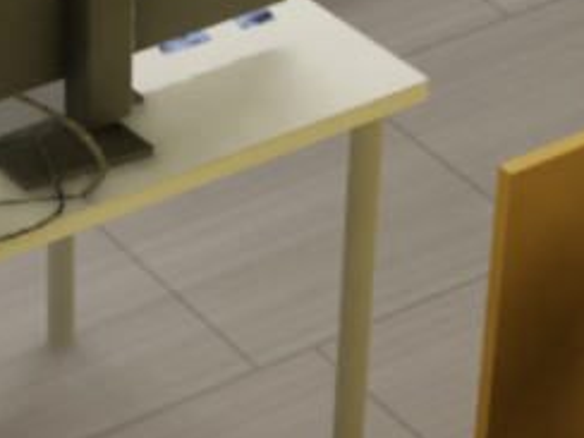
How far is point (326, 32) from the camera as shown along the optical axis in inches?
150.56

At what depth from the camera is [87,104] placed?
11.820 feet

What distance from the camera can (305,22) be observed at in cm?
383.9

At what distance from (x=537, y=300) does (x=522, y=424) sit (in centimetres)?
17.0

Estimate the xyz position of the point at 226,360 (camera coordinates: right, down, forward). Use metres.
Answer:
(-0.087, 0.186, 4.495)

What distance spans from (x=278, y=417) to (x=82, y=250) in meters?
0.444

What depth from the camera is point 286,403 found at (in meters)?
4.426

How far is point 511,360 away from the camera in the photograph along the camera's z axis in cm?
370.1

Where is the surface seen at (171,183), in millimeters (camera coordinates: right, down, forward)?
(-127, -38, 3588)

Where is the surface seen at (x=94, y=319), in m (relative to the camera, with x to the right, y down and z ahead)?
(-0.264, 0.134, 4.555)

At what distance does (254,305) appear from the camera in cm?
459.5

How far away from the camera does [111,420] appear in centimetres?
438.3

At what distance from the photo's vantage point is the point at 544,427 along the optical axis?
12.464 feet

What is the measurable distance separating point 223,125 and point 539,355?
427 millimetres

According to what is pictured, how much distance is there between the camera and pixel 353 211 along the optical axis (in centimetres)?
384.9

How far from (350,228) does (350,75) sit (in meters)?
0.201
